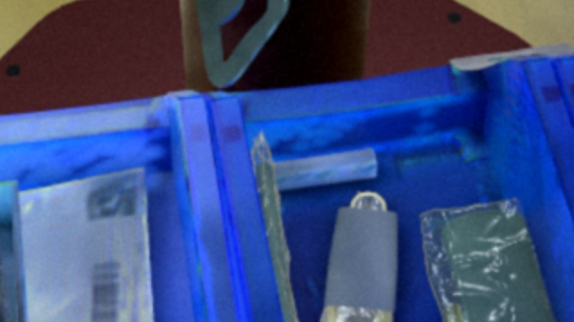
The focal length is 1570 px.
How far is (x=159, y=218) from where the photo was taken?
60.0cm

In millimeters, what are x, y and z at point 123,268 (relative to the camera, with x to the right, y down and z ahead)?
(-59, 39, 576)

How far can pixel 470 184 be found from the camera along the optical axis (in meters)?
0.610

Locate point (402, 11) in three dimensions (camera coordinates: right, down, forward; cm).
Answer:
(10.9, -14.2, 148.4)

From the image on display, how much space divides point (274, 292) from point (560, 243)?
0.344ft

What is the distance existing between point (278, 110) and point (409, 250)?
7.3 centimetres

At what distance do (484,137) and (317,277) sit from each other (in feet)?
0.303

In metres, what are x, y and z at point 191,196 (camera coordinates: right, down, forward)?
(-0.031, 0.012, 0.520)

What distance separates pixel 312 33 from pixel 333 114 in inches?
16.50

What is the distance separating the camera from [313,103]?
60.0 cm

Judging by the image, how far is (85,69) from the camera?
4.734 ft

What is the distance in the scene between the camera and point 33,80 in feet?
4.711

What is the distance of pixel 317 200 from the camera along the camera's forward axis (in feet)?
1.984

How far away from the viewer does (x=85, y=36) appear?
1.463 metres

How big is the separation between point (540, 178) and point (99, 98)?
91.5cm

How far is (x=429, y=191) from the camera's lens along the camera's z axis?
60.8cm

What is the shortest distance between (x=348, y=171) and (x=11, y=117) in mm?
128

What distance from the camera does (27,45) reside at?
1456mm

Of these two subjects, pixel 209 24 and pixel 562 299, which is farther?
pixel 562 299

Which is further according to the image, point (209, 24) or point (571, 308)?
point (571, 308)
